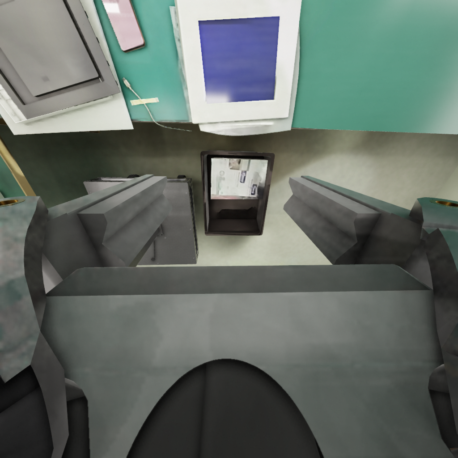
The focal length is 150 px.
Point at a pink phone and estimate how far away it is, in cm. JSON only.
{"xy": [117, 13], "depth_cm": 37.9}
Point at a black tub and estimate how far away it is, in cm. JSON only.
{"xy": [244, 216], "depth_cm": 114.0}
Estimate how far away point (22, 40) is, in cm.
37.7
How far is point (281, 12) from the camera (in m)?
0.38
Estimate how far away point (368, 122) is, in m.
0.53
